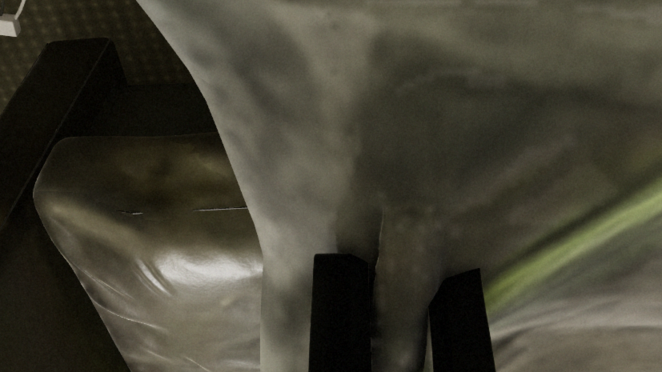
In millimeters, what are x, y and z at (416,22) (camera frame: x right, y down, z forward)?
(10, -19, 108)

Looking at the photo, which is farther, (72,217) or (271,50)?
(72,217)

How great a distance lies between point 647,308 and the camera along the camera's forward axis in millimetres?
145

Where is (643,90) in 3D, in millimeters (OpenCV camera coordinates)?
(38, -12, 113)

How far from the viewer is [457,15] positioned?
10.7 centimetres

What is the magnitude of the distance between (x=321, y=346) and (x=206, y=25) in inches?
1.64

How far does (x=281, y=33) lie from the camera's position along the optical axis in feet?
0.368

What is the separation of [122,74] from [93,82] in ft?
0.330

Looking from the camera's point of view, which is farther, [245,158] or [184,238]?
[184,238]

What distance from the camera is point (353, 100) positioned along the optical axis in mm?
114

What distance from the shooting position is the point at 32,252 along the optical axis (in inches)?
46.64

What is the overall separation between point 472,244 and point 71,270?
1230mm

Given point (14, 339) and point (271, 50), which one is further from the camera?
point (14, 339)

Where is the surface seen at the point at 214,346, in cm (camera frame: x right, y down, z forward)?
(-15.2, 21.0, 122.7)

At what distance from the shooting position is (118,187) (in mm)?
1103

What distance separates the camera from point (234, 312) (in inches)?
45.68

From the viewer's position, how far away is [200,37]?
11.8cm

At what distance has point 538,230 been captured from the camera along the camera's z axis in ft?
0.396

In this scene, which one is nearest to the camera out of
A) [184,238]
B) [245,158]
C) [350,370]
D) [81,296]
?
[350,370]

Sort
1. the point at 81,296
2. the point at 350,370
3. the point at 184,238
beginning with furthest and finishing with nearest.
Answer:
the point at 81,296
the point at 184,238
the point at 350,370

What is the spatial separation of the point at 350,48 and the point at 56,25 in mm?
1428

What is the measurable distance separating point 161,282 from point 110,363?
34.3cm

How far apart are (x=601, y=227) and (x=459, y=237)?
0.021 meters
